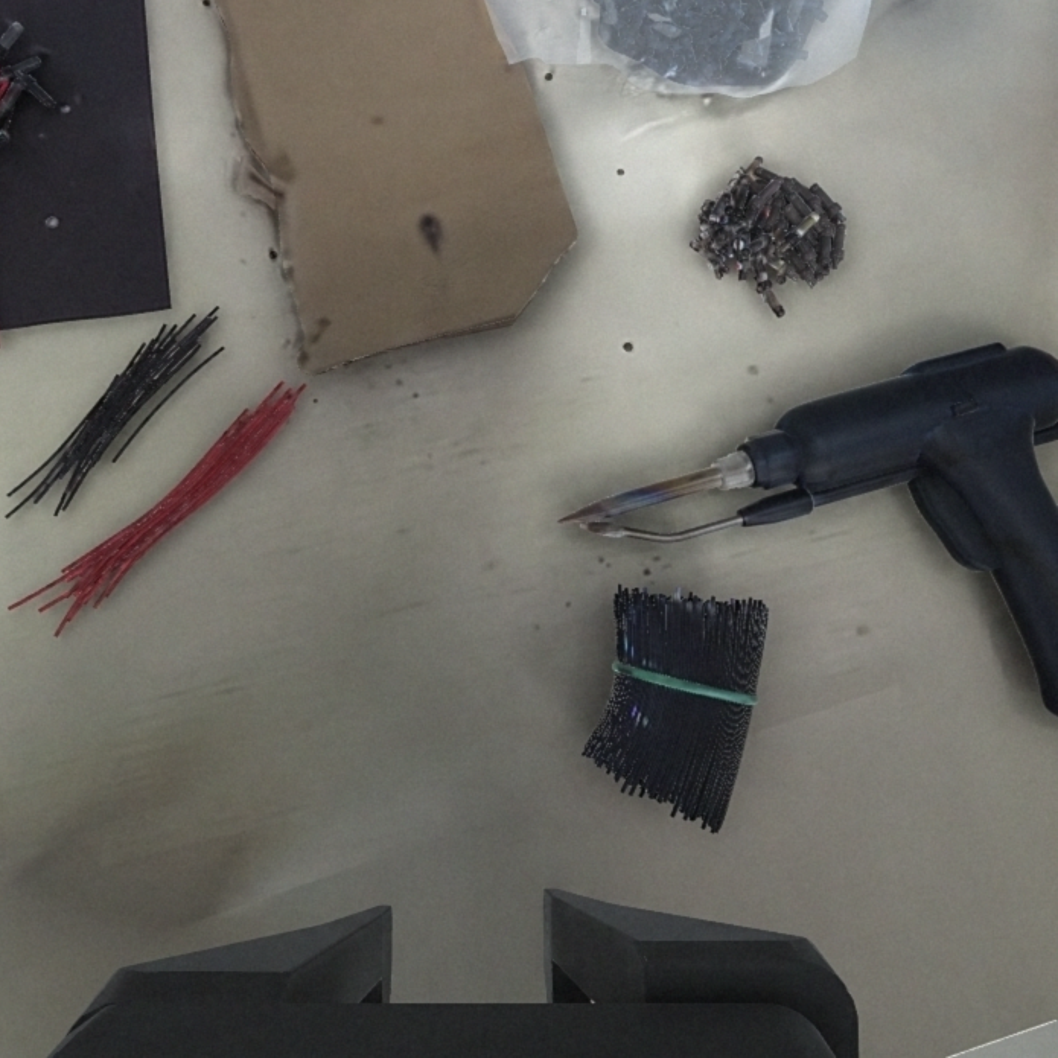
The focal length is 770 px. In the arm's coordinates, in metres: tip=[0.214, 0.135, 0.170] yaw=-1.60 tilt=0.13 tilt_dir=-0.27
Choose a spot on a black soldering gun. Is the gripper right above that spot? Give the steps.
Black soldering gun: pixel (962, 486)
Spot straight below the gripper: (458, 788)
Offset right in the picture ≈ 0.177 m
Offset up in the picture ≈ 0.103 m
Picture right, in the arm's axes = (cos(yaw), sin(yaw)) = (cos(-1.60), sin(-1.60)) = (-0.029, -1.000)
Picture up, in the arm's axes = (-sin(yaw), cos(yaw)) = (1.000, -0.029)
Move = offset right × picture right + offset up × picture up = 0.177 × (-0.029, -1.000) + 0.103 × (1.000, -0.029) = (0.098, -0.180) m
Goal = tip + move = (0.214, 0.135) + (0.098, -0.180) = (0.312, -0.045) m
Distance to move = √(0.098² + (-0.180)²) = 0.205 m
Lined up (within 0.02 m)? 0.205 ≥ 0.02, so no
